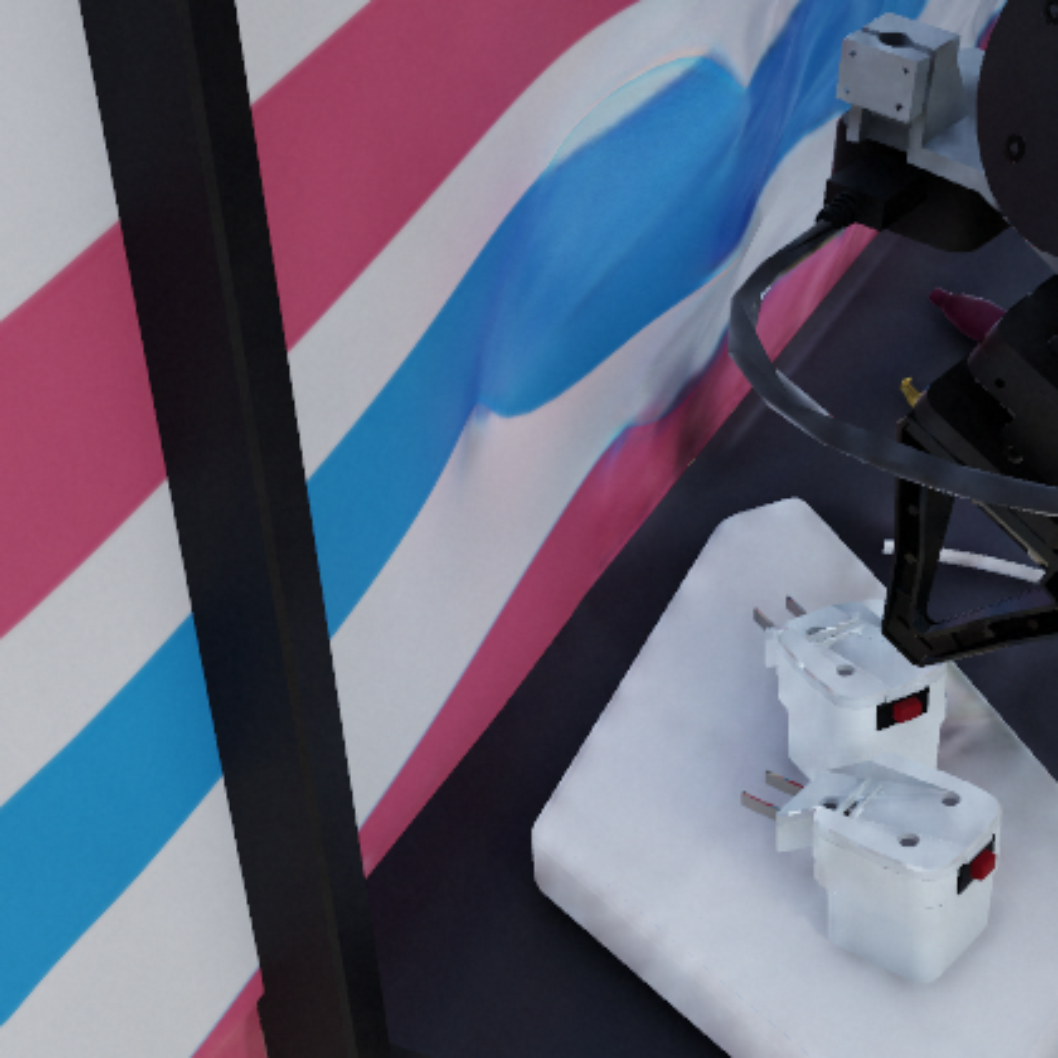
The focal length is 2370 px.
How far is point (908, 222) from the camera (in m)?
0.570
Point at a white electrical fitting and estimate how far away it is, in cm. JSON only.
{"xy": [913, 877], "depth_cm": 67.8}
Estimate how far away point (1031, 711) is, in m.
0.831
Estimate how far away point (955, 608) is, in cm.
88.1
